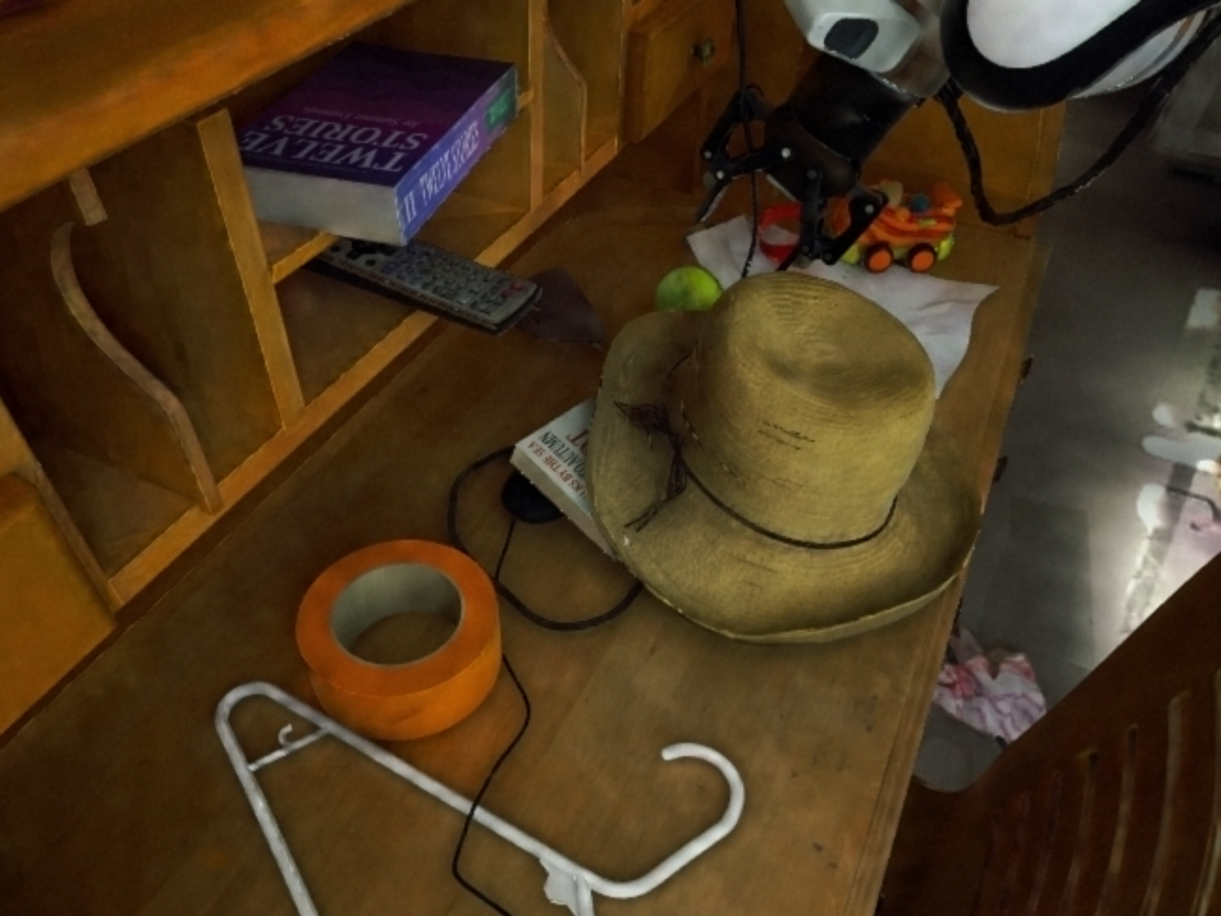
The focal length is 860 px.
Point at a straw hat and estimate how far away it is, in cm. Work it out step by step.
Pixel: (800, 416)
Edge pixels: (600, 530), (934, 407)
Size in pixels = √((934 − 600)² + (530 − 407)²) = 356 px
True size ≈ 22.1 cm
Distance = focal length × true size / size in pixels = 860 × 22.1 / 356 = 53.4 cm
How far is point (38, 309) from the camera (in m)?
0.365
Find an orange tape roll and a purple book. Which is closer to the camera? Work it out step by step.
Orange tape roll: at (371, 585), depth ≈ 54.5 cm
Purple book: at (373, 115), depth ≈ 46.1 cm
Depths: 46.1 < 54.5
Closer to the camera: purple book
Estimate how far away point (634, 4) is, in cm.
65.9
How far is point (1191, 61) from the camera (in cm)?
42.1
